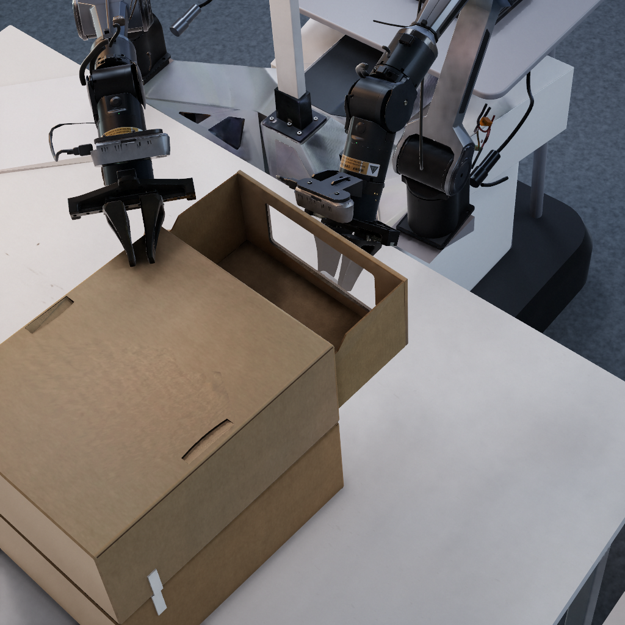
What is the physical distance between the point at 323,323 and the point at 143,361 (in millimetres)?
267

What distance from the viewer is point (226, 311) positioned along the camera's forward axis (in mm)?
1392

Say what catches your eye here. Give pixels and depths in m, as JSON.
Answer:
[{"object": "brown cardboard box", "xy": [174, 408], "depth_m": 1.312}]

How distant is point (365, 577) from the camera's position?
1491 mm

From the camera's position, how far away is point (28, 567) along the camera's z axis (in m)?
1.48

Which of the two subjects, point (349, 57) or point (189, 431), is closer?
point (189, 431)

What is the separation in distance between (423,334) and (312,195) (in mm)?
321

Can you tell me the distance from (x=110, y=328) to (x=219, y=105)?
824 millimetres

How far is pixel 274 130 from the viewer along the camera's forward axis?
2003 millimetres

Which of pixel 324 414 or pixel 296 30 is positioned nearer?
pixel 324 414

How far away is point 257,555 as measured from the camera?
4.860 feet

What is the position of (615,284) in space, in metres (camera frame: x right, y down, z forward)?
(0.643, -0.059, 2.701)

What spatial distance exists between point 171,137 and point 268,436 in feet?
2.58

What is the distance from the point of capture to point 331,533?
60.29 inches

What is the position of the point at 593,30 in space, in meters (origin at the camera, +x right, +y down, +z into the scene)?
(0.715, -0.716, 3.239)

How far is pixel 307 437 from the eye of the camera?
141.8 cm

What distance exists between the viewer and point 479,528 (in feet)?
5.00

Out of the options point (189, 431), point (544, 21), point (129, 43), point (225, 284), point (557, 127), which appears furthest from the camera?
point (557, 127)
